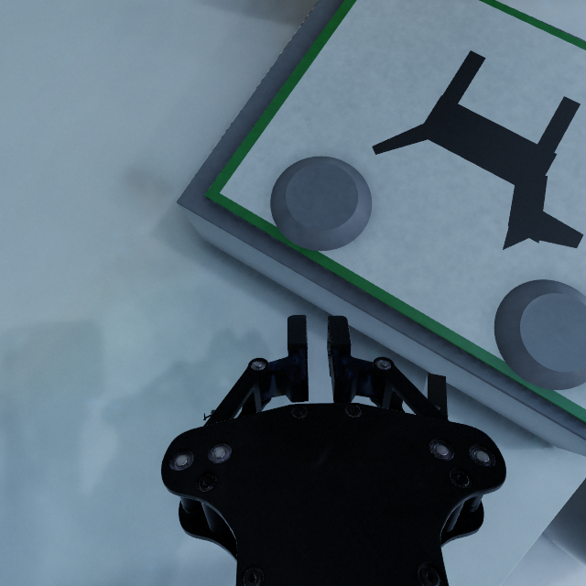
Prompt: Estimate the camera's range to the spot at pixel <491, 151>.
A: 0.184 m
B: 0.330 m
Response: A

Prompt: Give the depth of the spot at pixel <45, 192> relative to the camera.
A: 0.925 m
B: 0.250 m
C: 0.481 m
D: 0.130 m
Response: B

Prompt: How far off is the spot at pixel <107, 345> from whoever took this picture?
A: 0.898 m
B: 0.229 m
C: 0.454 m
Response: B

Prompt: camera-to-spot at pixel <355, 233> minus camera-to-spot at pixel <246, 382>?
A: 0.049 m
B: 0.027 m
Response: A

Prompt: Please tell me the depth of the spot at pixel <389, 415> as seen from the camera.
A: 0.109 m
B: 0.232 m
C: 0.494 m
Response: A

